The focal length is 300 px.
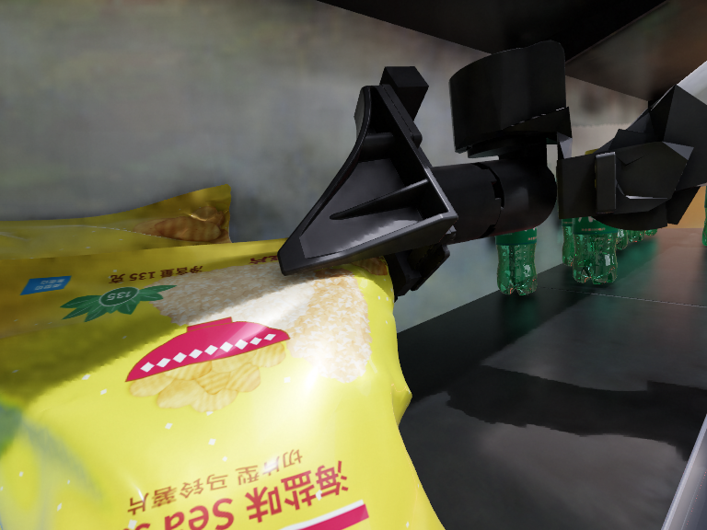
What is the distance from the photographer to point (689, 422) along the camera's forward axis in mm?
246

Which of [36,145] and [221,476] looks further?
[36,145]

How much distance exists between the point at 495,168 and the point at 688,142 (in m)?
0.086

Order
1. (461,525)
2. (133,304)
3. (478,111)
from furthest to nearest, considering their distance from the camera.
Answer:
(478,111)
(461,525)
(133,304)

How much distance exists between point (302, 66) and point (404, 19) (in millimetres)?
168

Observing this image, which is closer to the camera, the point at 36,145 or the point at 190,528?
the point at 190,528

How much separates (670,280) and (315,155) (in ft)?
2.079

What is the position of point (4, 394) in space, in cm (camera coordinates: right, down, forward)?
(-11.2, 4.1, 8.5)

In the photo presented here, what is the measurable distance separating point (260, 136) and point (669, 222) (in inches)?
12.15

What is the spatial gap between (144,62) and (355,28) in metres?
0.243

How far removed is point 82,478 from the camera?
2.87 inches

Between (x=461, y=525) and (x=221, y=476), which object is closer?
(x=221, y=476)

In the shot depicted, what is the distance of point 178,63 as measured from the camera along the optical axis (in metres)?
0.249

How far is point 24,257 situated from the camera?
5.99 inches

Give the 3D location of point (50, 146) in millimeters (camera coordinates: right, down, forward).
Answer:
(-225, -88, 201)

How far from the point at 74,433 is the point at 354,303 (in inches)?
3.78

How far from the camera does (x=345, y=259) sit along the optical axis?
0.136 m

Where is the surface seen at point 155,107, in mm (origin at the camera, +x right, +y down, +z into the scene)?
(-170, -134, 240)

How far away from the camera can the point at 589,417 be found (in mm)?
256

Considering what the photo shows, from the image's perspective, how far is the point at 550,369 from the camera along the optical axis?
326 mm

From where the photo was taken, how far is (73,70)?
0.206 m

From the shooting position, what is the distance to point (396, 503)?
0.086m

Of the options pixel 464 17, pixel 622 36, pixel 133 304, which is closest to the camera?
pixel 133 304
